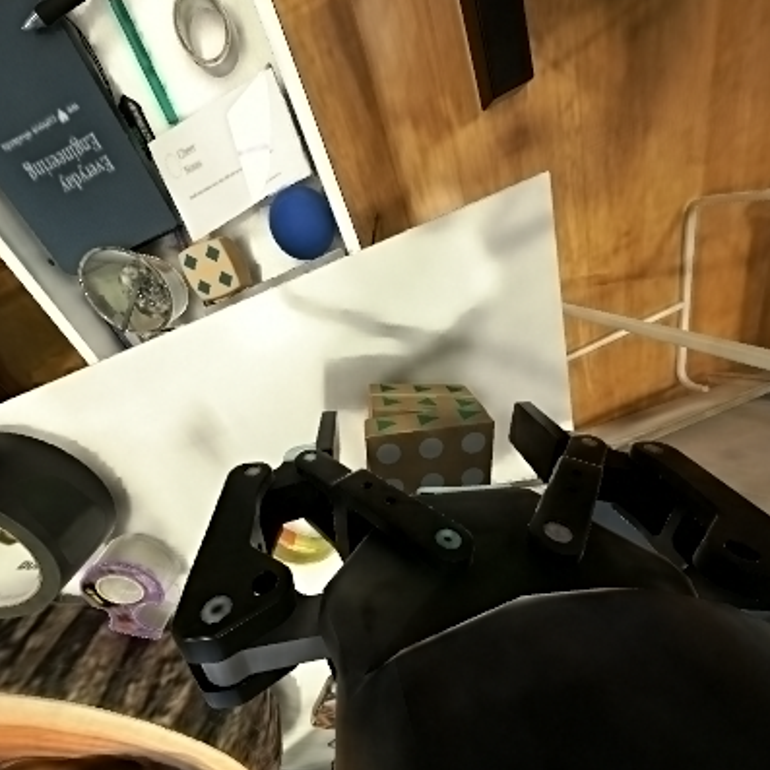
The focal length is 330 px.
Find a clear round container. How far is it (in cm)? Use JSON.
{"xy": [109, 293], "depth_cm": 35.0}
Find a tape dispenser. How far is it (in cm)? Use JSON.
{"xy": [146, 592], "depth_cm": 22.3}
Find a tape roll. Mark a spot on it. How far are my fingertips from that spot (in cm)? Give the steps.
Where the fingertips would meet: at (423, 412), depth ≈ 17.2 cm
Tape roll: at (183, 14), depth ≈ 27.6 cm
Forward = object depth - fingertip depth = 27.6 - 17.2 = 10.4 cm
Right of the fingertips ≈ -18.5 cm
Down from the fingertips ≈ -33.9 cm
Total distance = √(forward² + right² + down²) = √(10.4² + (-18.5)² + (-33.9)²) = 40.0 cm
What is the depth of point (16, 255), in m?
0.310
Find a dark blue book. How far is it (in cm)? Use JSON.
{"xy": [28, 84], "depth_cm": 28.0}
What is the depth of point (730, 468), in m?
0.674
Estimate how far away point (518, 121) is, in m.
0.717
